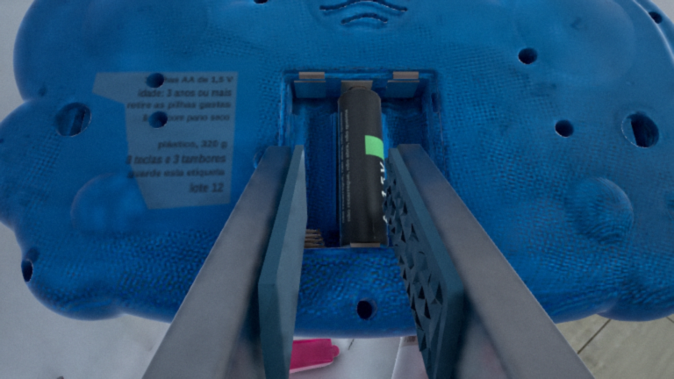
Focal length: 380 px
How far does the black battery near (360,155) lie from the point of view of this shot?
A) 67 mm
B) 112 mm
B
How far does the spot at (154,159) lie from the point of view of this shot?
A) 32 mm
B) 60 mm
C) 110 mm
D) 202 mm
C
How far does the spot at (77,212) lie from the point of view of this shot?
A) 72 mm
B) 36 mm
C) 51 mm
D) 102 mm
D
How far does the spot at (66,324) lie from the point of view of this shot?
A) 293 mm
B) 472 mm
A
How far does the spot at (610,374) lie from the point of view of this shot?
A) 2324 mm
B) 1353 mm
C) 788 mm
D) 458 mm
B
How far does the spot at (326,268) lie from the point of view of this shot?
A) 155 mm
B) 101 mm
B
